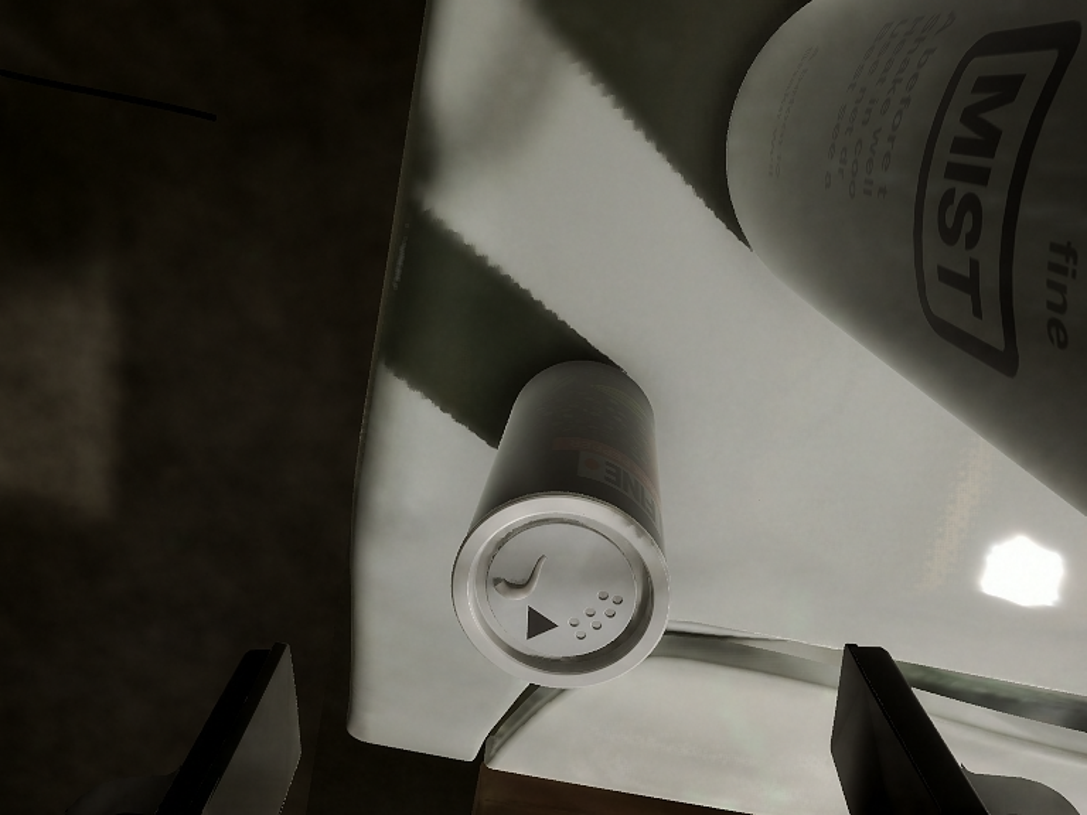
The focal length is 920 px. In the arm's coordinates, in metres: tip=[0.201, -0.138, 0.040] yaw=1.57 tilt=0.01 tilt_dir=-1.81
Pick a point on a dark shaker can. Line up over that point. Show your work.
Dark shaker can: pixel (583, 546)
Spot straight below the gripper: (561, 605)
Error right in the picture ≈ 0.004 m
Error up in the picture ≈ 0.013 m
Picture right, in the arm's axes = (cos(yaw), sin(yaw)) = (cos(1.57), sin(1.57)) = (0.001, 1.000)
Picture up, in the arm's axes = (-sin(yaw), cos(yaw)) = (-1.000, 0.001)
Move = error right * picture right + error up * picture up = 0.004 * (0.001, 1.000) + 0.013 * (-1.000, 0.001) = (-0.013, 0.004) m
New position = tip + move = (0.201, -0.138) + (-0.013, 0.004) = (0.188, -0.134) m
Length of the move = sqrt((-0.013)^2 + 0.004^2) = 0.014 m
Lined up to begin with (within 0.02 m)? 0.014 < 0.02, so yes
